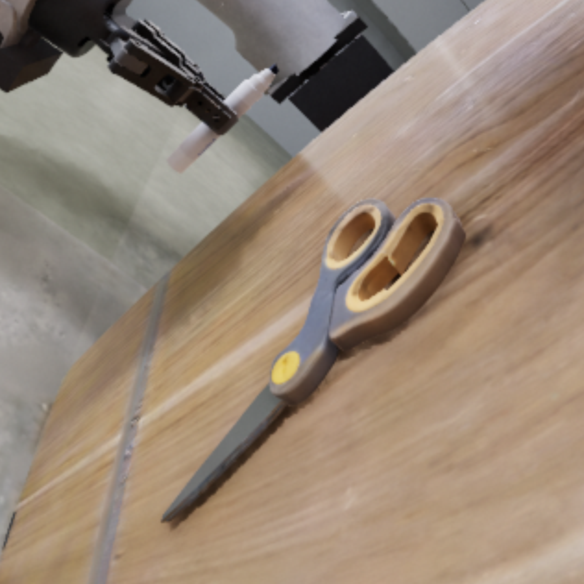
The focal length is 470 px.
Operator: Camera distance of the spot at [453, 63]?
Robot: Approximately 12.7 in.
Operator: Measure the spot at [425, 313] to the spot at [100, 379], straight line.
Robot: Approximately 14.1 in.
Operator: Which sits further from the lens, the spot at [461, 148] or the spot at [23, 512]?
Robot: The spot at [23, 512].
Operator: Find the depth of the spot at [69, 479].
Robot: Approximately 13.4 in.
